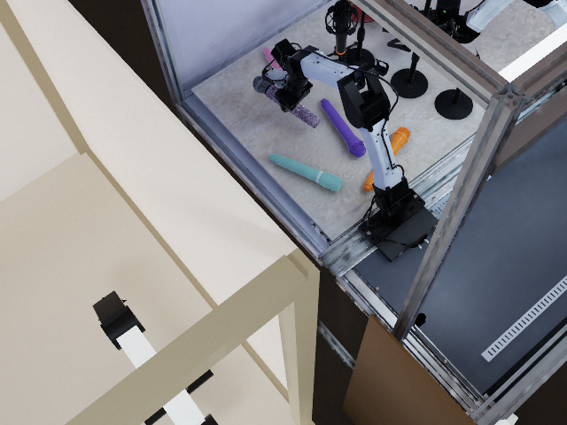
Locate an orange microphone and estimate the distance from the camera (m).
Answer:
(400,135), 1.787 m

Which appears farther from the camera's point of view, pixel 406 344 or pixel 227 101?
pixel 227 101

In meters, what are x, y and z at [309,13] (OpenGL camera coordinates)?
(0.091, 0.696, -2.123)

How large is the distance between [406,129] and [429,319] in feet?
1.858

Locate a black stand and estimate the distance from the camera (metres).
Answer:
(463,105), 1.870 metres

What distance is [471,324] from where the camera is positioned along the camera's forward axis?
1567mm

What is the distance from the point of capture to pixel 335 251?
1671 millimetres

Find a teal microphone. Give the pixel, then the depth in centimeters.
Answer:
[329,180], 173.1 centimeters

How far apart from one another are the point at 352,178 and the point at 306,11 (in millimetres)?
707

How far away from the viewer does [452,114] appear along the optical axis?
1863mm

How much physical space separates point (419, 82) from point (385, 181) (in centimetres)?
52.7

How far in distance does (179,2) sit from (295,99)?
0.428 m

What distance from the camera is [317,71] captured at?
1.512m

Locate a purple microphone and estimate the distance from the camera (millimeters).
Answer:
(358, 145), 1776 millimeters

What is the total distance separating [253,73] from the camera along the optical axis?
1977mm

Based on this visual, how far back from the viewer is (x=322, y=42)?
6.649 feet

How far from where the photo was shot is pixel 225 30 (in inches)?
75.74

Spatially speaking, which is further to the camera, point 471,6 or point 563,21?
point 471,6

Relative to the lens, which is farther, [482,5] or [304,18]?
[304,18]

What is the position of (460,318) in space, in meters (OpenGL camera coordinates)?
(0.457, -0.273, -1.576)

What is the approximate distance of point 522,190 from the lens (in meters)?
1.741
